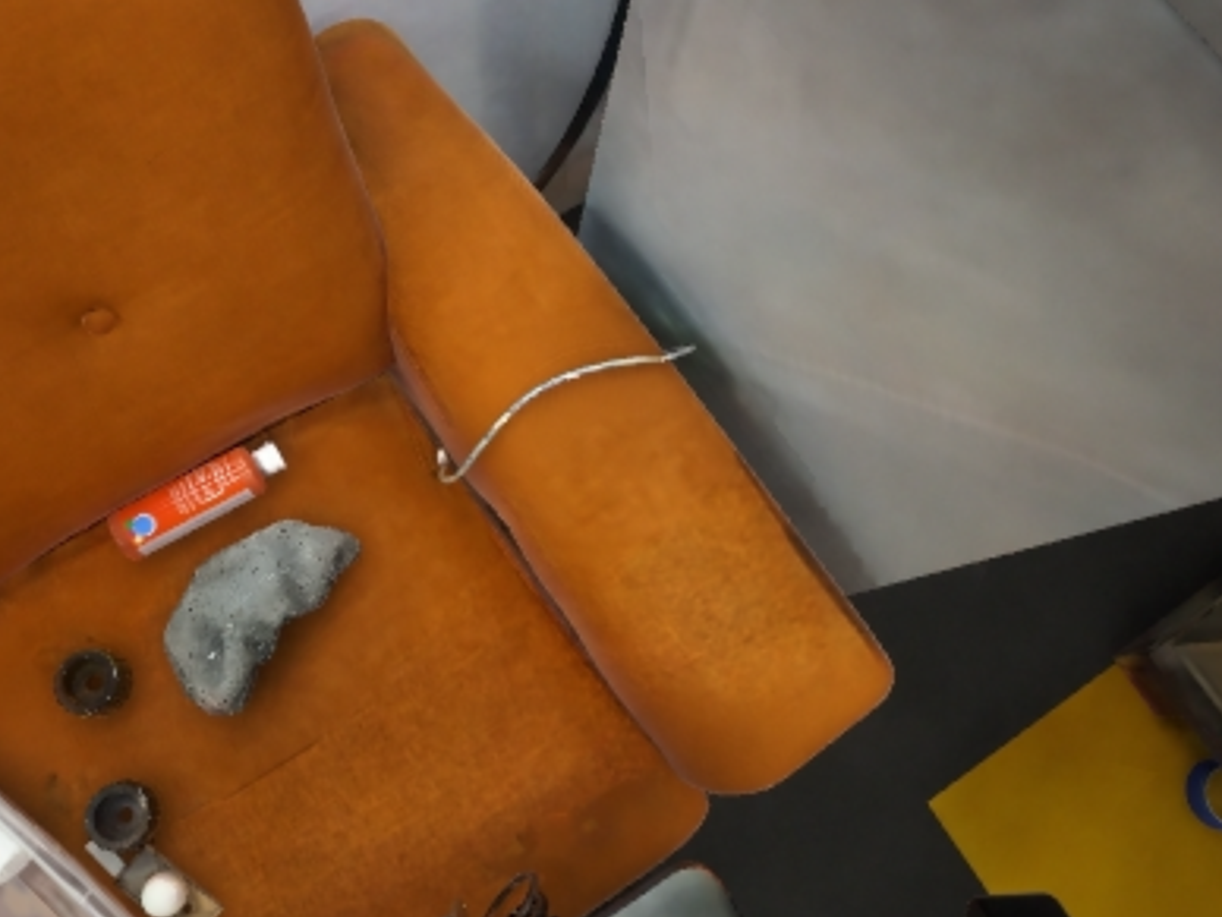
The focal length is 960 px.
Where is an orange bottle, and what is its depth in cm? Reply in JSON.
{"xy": [155, 512], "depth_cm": 87.6}
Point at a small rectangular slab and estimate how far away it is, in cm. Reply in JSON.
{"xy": [146, 858], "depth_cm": 84.5}
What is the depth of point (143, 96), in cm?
64.6
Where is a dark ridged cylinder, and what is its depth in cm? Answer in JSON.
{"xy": [70, 697], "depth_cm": 85.4}
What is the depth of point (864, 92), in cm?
52.0
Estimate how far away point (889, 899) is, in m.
1.297
